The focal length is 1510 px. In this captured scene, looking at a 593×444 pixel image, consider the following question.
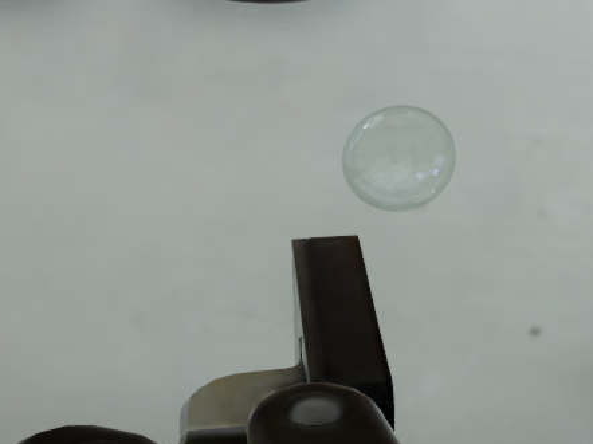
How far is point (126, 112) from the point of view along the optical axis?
0.847 feet

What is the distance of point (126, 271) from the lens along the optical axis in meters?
0.269

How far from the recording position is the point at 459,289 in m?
0.274

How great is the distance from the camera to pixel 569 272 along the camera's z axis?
274mm

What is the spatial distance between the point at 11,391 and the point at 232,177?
58mm

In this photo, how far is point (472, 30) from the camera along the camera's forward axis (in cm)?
25.6

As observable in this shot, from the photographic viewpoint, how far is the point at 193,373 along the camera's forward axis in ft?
0.910

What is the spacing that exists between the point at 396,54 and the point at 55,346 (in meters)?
0.081

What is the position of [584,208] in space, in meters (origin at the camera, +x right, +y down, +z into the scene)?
(0.051, -0.002, 0.269)

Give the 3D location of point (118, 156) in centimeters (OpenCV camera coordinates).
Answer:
(-3.1, -1.1, 26.1)

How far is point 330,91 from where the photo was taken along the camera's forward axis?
0.259m

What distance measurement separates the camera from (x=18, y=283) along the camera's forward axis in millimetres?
269

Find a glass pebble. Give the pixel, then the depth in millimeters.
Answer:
(400, 140), 255 millimeters
